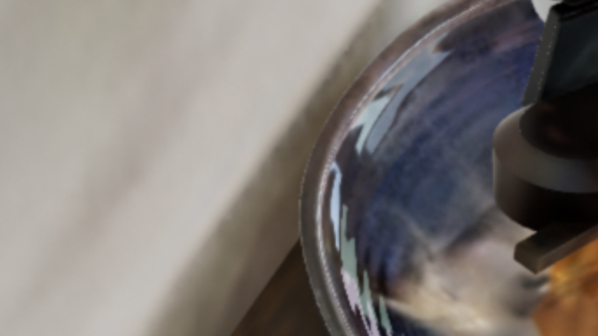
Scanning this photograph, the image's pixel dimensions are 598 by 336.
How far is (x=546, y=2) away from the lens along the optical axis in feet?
3.798

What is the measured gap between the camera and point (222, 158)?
122.5 centimetres

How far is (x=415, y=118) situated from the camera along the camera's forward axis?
1.305 meters

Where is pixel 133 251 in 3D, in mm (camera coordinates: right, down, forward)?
(-43, 22, 1179)

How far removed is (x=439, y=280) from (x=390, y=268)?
16 millimetres

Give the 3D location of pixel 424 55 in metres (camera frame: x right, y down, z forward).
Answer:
(0.036, -0.033, 1.312)

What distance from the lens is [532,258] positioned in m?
1.132

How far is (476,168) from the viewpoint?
130.9 cm

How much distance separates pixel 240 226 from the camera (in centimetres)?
125.7

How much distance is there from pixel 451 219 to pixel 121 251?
0.501 ft

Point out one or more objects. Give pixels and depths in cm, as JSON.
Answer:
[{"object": "black rounded block", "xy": [537, 168], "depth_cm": 113.8}]

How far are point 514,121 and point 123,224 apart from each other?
105mm

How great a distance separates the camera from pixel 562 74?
3.812 feet

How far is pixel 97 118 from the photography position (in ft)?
3.686
